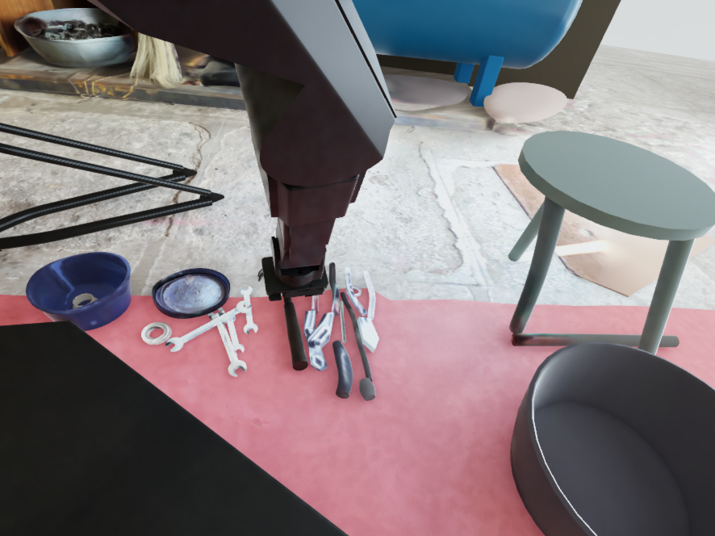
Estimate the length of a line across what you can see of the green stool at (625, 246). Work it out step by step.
Actual span ≈ 31.6 cm
Opposite edges: (520, 236), (689, 253)
Span in the image = √((689 - 520)² + (253 - 236)²) = 170 px
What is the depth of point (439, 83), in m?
1.553
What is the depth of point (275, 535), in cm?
25.6
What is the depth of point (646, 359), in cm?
58.9
